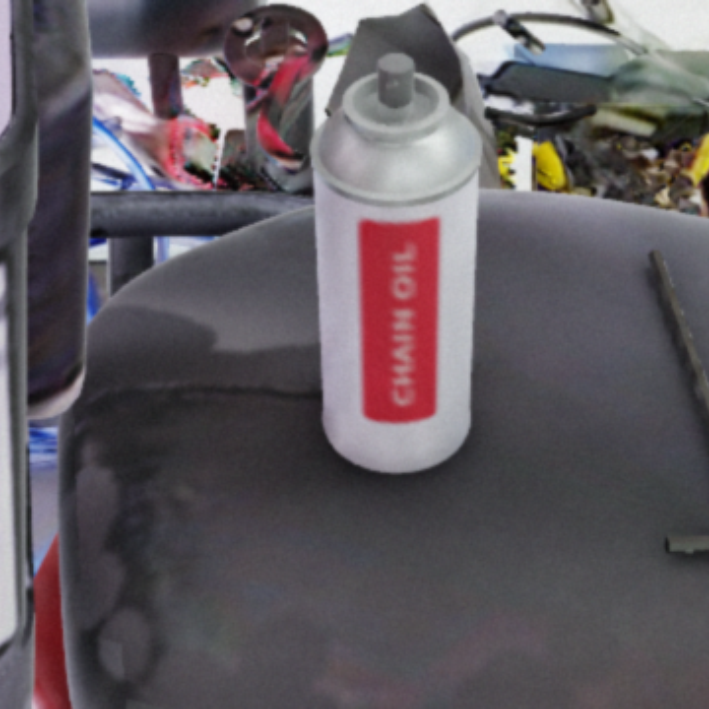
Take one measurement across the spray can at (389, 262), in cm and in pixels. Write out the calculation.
Real size ≈ 5.0 cm
Opposite edges: (317, 262), (474, 262)
Size in the image = 474 - 317 = 157 px
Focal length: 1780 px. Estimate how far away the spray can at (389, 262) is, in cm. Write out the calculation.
Distance from the camera = focal length × real size / size in the image = 1780 × 5.0 / 157 = 56.7 cm
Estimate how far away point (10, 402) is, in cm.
41.0
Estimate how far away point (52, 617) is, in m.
0.719
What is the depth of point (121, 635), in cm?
59.9
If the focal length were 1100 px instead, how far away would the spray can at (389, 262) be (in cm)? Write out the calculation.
Distance from the camera = focal length × real size / size in the image = 1100 × 5.0 / 157 = 35.0 cm
